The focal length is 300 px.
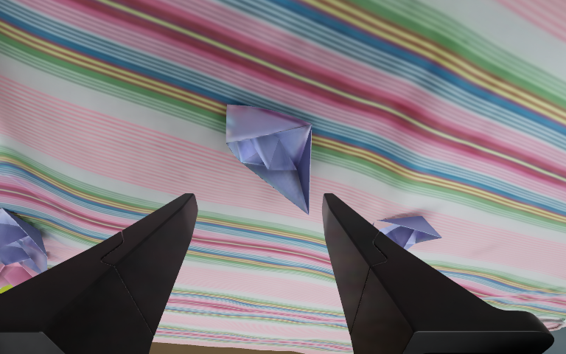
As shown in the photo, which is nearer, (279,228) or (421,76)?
(421,76)

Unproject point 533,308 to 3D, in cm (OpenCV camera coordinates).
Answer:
(36.8, 19.3, 43.5)

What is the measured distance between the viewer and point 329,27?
0.413 feet

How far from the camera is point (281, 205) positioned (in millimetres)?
221

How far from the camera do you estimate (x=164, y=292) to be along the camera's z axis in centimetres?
10.2

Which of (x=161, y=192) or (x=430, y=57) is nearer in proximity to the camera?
(x=430, y=57)

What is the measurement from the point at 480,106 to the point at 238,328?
46.1 cm

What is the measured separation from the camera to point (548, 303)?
419 millimetres

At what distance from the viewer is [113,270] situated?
0.07m

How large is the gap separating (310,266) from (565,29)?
25.8cm

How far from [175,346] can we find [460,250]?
58.6 centimetres

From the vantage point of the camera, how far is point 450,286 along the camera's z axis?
0.219 ft

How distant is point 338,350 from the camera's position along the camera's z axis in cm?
63.0

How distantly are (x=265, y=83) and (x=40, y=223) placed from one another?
0.797 ft

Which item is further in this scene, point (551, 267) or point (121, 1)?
point (551, 267)

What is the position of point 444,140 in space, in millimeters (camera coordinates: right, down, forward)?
(92, -21, 168)

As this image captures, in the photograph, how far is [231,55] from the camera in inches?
5.32
